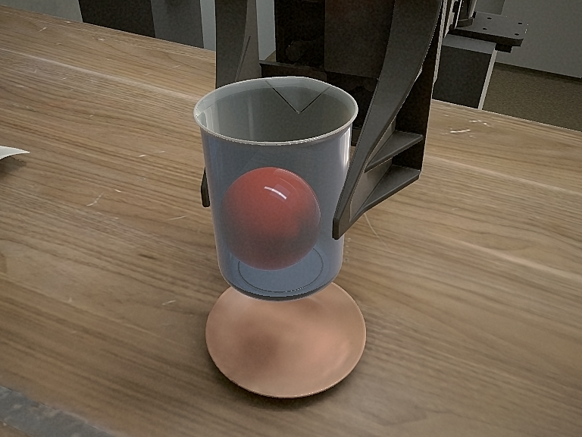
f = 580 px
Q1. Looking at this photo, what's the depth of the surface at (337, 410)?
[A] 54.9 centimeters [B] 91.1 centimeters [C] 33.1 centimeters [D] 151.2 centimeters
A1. [C] 33.1 centimeters

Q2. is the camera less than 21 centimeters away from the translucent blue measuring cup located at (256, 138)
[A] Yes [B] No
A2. [B] No

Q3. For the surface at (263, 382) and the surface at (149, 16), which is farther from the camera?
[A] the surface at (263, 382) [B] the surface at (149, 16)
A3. [B] the surface at (149, 16)

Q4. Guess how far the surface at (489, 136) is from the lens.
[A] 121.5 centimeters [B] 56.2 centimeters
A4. [B] 56.2 centimeters

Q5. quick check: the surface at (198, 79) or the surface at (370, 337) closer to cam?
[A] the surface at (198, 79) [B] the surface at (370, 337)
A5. [B] the surface at (370, 337)

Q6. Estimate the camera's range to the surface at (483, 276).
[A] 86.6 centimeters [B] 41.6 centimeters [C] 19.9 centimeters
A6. [B] 41.6 centimeters

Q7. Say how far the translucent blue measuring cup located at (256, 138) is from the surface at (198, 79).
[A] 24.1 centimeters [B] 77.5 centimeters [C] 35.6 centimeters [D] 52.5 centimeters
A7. [C] 35.6 centimeters

